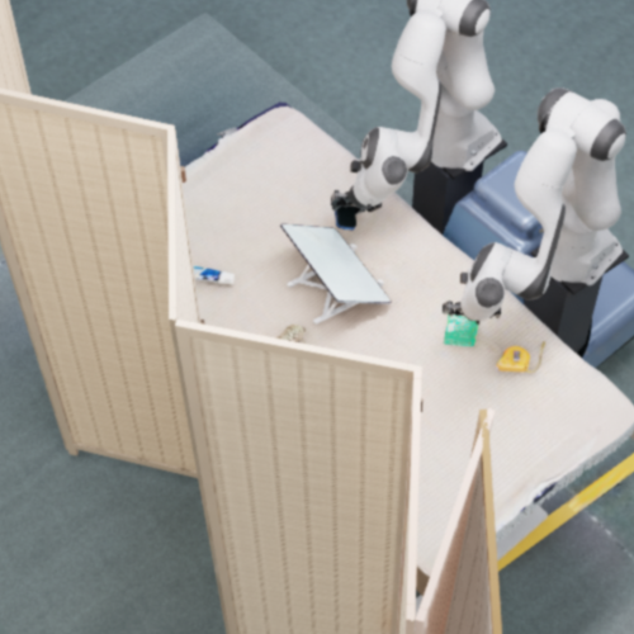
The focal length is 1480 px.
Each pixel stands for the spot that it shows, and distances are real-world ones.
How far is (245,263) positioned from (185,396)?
103.3 cm

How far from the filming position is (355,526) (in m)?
3.39

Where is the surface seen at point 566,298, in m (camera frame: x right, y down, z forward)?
(0.674, -0.050, 4.009)

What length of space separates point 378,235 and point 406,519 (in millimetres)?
1082

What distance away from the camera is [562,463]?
370.2cm

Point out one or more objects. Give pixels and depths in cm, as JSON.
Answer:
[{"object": "folding screen", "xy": [334, 444], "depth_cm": 308.2}, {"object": "whiteboard", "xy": [339, 258], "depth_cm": 395.1}]

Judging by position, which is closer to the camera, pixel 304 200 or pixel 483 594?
pixel 483 594

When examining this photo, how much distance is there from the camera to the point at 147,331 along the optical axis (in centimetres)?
384.0

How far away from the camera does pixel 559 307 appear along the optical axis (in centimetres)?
406.2

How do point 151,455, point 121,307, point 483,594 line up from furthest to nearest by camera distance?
point 151,455 → point 121,307 → point 483,594

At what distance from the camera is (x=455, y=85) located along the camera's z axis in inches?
153.81

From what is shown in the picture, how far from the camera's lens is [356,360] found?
2772mm

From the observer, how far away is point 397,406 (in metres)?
2.89

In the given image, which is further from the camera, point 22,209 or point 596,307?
point 596,307

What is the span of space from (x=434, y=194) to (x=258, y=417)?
4.810 feet

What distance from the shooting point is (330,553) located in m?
3.54

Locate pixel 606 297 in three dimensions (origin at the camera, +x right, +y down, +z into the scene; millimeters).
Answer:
(883, -60, 4518)

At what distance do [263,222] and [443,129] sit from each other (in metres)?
0.56
